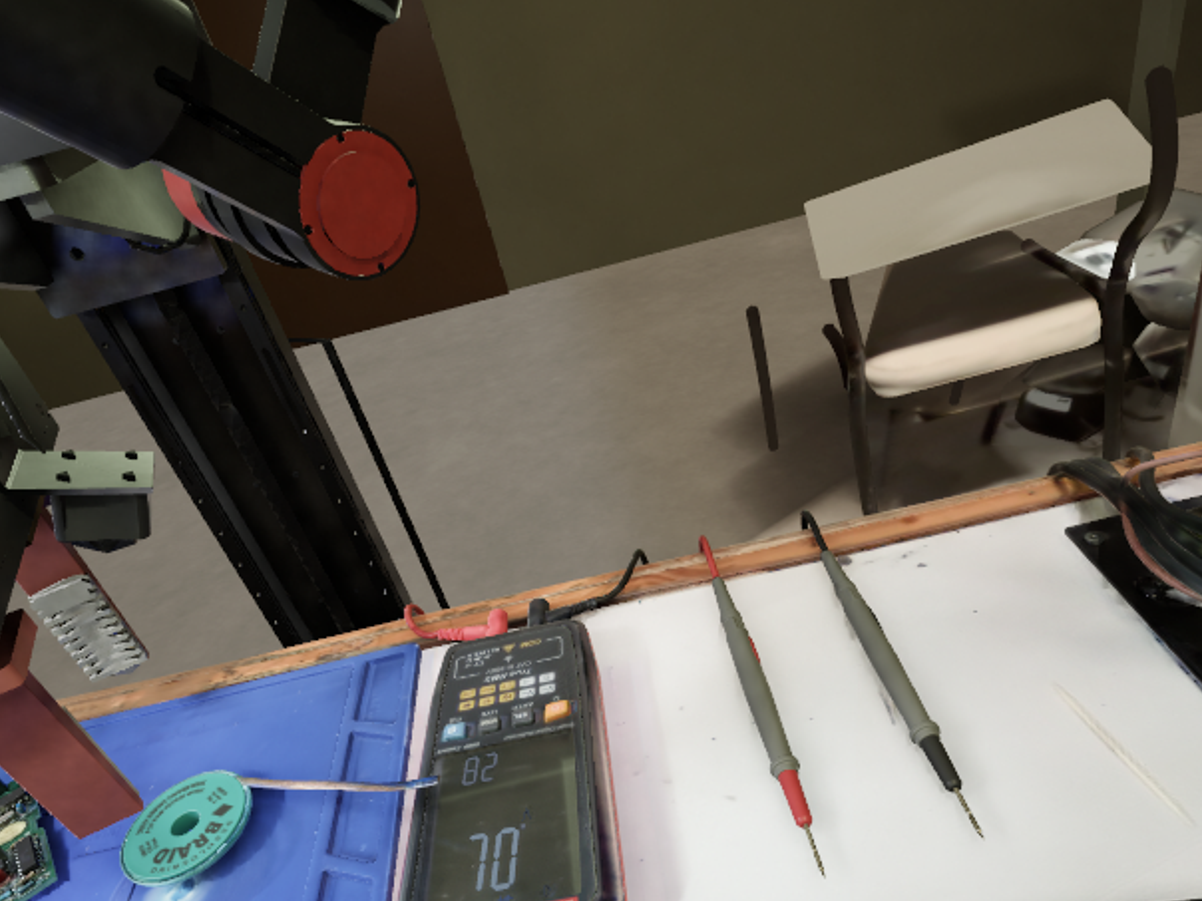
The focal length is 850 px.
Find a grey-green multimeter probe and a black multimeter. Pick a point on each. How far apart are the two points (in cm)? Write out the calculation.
Grey-green multimeter probe: at (864, 621), depth ≈ 33.5 cm
Black multimeter: at (474, 876), depth ≈ 27.4 cm
Offset across the image ≈ 16.3 cm
Depth offset = 33.5 - 27.4 = 6.1 cm
Total distance = sqrt(offset across the image^2 + depth offset^2) = sqrt(16.3^2 + 6.1^2) = 17.4 cm
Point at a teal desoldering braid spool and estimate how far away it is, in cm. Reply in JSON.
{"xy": [170, 820], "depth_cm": 32.5}
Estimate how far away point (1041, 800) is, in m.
0.269
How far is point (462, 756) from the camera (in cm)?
31.5
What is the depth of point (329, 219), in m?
0.349
